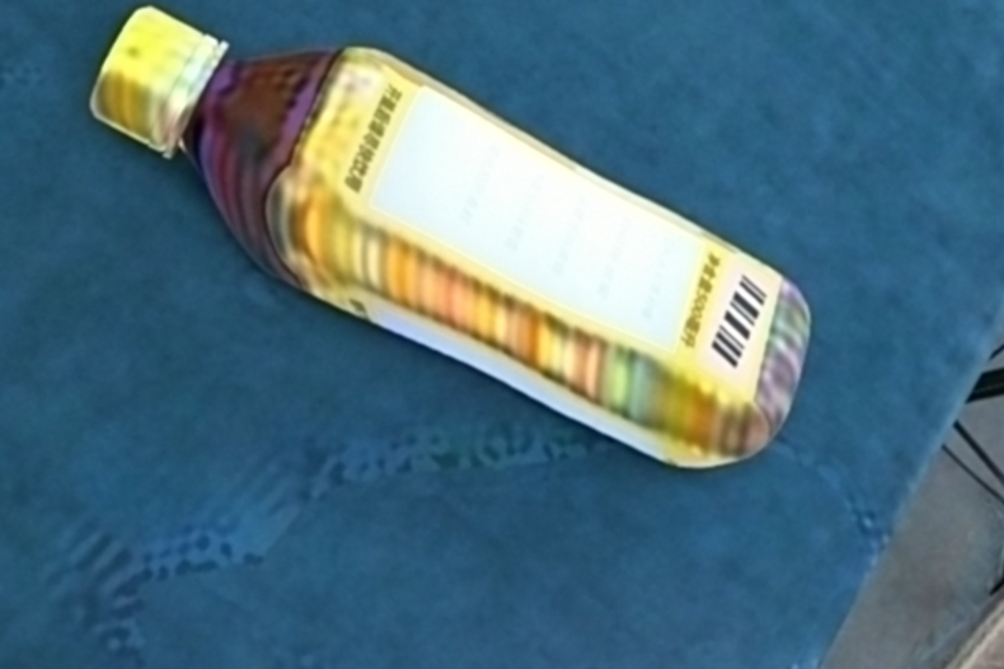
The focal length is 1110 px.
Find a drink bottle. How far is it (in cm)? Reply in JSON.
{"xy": [332, 188], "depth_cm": 27.9}
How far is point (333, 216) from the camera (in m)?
0.28
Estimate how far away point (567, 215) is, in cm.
30.7
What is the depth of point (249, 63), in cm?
29.4
